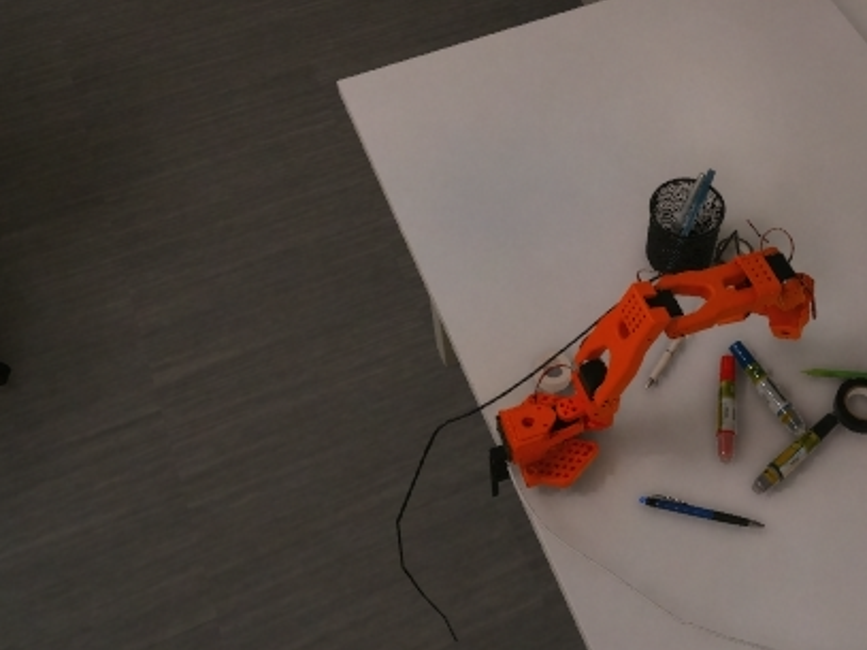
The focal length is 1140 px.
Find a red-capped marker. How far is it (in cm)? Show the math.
Pixel: (725, 433)
Endpoints: (726, 379), (726, 464)
Size in pixels = 464 - 379 = 85 px
True size ≈ 10.0 cm
Depth = focal length * true size / size in pixels = 1140 * 10.0 / 85 = 134.1 cm
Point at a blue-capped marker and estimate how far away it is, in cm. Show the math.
Pixel: (789, 412)
Endpoints: (749, 366), (802, 433)
Size in pixels = sqrt((802 - 749)^2 + (433 - 366)^2) = 85 px
True size ≈ 9.7 cm
Depth = focal length * true size / size in pixels = 1140 * 9.7 / 85 = 130.1 cm
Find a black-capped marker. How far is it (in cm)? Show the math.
Pixel: (795, 457)
Endpoints: (755, 492), (814, 432)
Size in pixels = sqrt((814 - 755)^2 + (492 - 432)^2) = 84 px
True size ≈ 9.9 cm
Depth = focal length * true size / size in pixels = 1140 * 9.9 / 84 = 134.4 cm
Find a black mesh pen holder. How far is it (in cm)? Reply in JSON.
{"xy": [699, 250], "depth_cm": 137.1}
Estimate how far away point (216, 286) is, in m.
2.240
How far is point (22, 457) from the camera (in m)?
2.018
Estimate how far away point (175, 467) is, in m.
2.017
